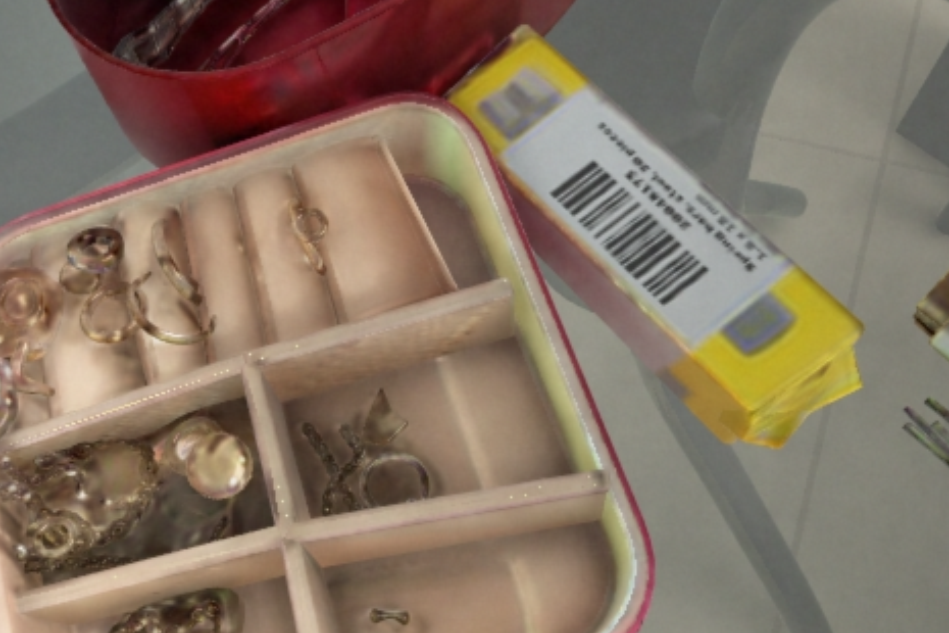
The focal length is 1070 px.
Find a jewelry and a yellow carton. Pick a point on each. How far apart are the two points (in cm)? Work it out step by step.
Jewelry: pixel (158, 627), depth ≈ 18.9 cm
Yellow carton: pixel (545, 141), depth ≈ 20.4 cm
Difference in the image plane ≈ 11.3 cm
Depth difference = 20.4 - 18.9 = 1.5 cm
Total distance = √(difference in the image plane² + depth difference²) = √(11.3² + 1.5²) = 11.4 cm
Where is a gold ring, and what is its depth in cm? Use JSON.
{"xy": [78, 282], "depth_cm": 20.4}
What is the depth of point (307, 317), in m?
0.199
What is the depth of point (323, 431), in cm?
20.9
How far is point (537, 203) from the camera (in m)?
0.201
